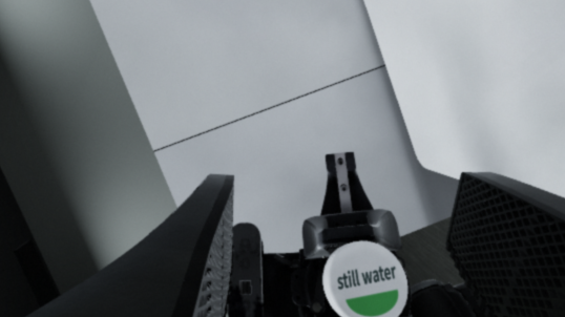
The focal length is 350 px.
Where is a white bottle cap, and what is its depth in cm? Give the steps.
Position in the image: (352, 274)
Endpoints: (323, 284), (407, 284)
Span in pixels = 407 − 323 = 84 px
Physical span ≈ 3.2 cm
Distance from the camera = focal length × physical span / span in pixels = 350 × 3.2 / 84 = 13.3 cm
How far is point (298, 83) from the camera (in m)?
0.767
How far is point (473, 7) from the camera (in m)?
0.438
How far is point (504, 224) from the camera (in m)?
0.066
